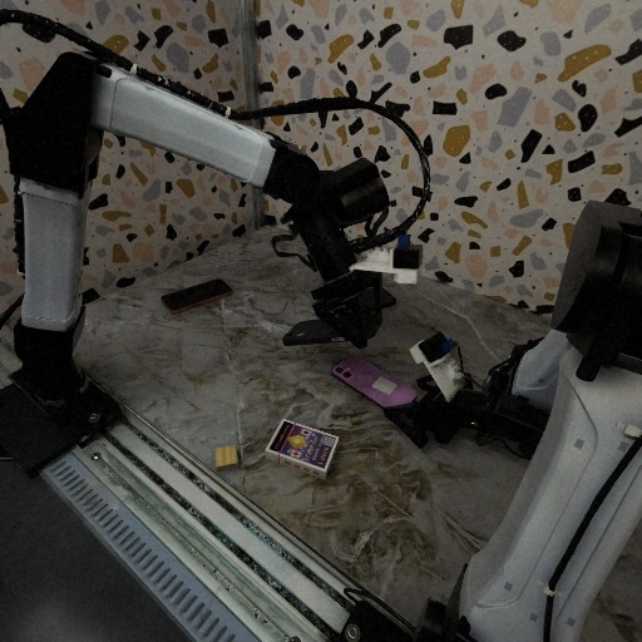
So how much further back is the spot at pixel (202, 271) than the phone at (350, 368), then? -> roughly 10.7 inches
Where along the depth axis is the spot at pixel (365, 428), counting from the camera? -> roughly 22.7 inches
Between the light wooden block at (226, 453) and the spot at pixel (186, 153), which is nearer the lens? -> the spot at pixel (186, 153)
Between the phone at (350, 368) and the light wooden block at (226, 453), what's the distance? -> roughly 10.4 inches
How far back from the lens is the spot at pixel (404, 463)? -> roughly 20.9 inches
